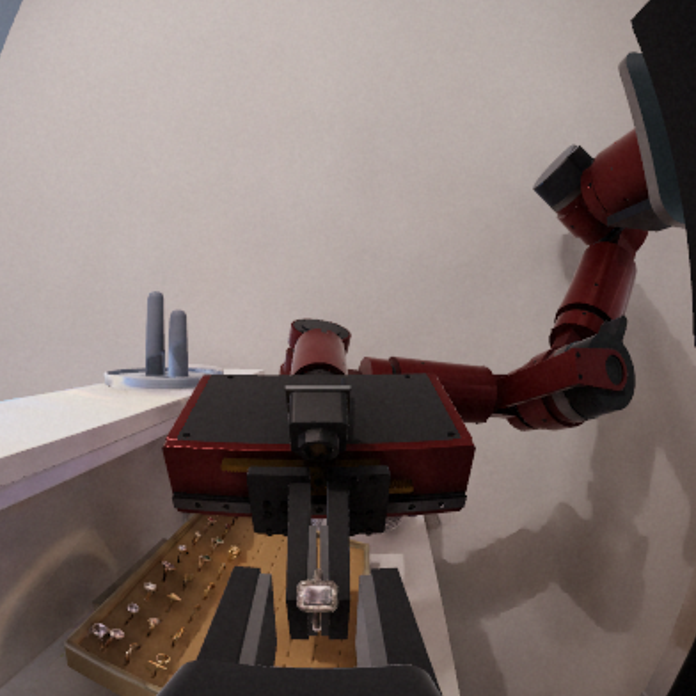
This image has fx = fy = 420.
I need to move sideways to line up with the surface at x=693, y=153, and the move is 30.4 cm to the right.
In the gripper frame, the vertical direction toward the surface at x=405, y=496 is down.
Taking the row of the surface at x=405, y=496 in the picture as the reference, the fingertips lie below it.
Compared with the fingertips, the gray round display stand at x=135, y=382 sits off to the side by 19.6 cm to the left.
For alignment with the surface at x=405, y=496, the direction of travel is right.
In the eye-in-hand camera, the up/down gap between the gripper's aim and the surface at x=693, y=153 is 20.4 cm up.
